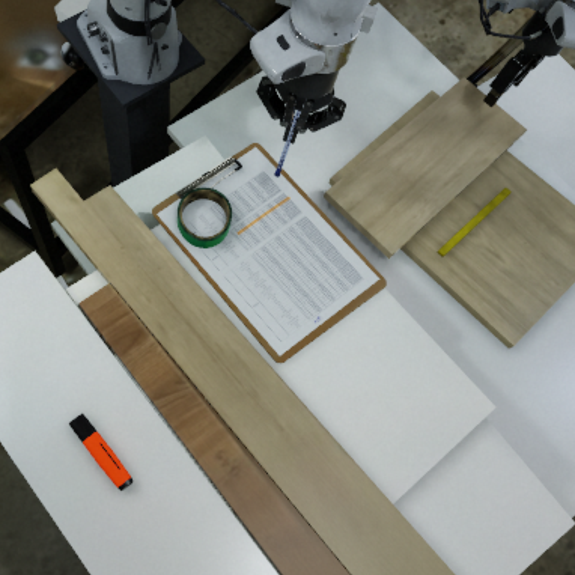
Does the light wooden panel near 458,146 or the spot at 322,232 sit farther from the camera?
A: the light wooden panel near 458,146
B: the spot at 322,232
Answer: A: the light wooden panel near 458,146
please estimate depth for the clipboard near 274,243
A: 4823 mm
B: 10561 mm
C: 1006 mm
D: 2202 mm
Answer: C: 1006 mm
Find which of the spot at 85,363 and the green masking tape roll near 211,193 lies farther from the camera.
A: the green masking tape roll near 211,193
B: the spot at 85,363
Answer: A: the green masking tape roll near 211,193
